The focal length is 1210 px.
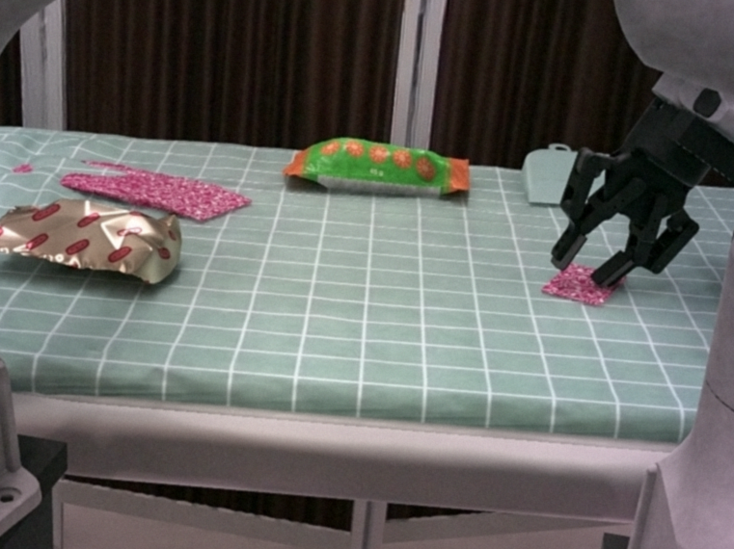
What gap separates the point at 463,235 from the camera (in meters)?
1.209

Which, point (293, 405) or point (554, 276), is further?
point (554, 276)

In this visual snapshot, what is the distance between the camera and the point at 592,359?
0.959m

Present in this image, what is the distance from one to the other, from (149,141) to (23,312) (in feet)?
1.706

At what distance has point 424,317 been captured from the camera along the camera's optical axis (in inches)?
39.95

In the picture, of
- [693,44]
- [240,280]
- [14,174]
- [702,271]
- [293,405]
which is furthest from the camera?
[14,174]

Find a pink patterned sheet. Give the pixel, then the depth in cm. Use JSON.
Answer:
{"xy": [134, 175], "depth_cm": 128.3}

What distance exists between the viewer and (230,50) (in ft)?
5.042

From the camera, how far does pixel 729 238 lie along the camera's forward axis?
4.147 feet

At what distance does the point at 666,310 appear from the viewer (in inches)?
41.99

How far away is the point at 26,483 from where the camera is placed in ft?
2.276

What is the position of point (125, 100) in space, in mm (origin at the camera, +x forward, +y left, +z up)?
(1589, 318, 230)

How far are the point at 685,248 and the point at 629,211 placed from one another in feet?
0.615

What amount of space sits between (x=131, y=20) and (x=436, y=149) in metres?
0.427

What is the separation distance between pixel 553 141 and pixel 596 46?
135 mm

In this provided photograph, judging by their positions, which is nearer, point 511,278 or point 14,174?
point 511,278

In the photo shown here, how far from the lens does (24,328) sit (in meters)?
0.931

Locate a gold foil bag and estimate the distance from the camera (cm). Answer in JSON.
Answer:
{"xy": [139, 239], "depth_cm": 100.9}

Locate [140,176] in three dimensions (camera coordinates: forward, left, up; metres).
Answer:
(1.282, 0.241, 0.104)
